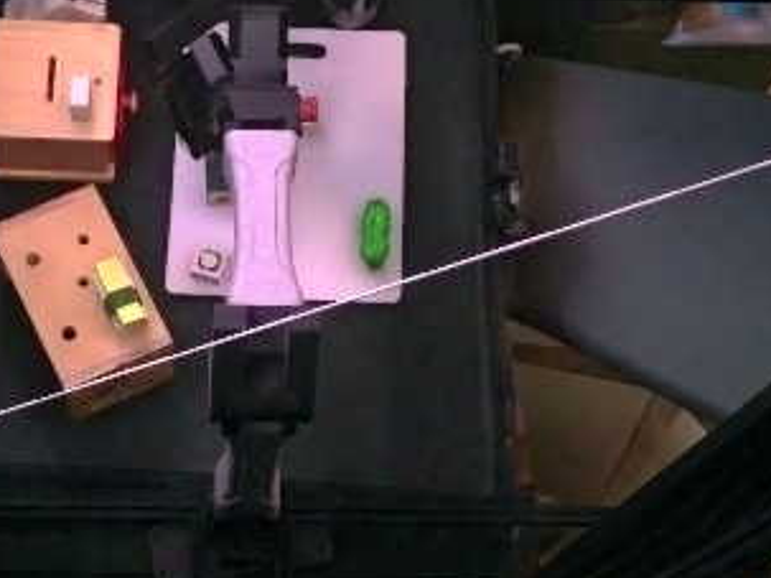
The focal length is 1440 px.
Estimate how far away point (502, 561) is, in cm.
160.3
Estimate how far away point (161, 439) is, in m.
1.632
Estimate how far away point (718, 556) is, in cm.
99.6
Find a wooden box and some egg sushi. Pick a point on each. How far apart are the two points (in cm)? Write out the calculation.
Wooden box: at (36, 52), depth ≈ 164.4 cm
Egg sushi: at (133, 319), depth ≈ 149.8 cm
Difference in the image plane ≈ 33.8 cm
Depth difference = 164.4 − 149.8 = 14.6 cm
Straight-line distance = √(difference in the image plane² + depth difference²) = √(33.8² + 14.6²) = 36.8 cm
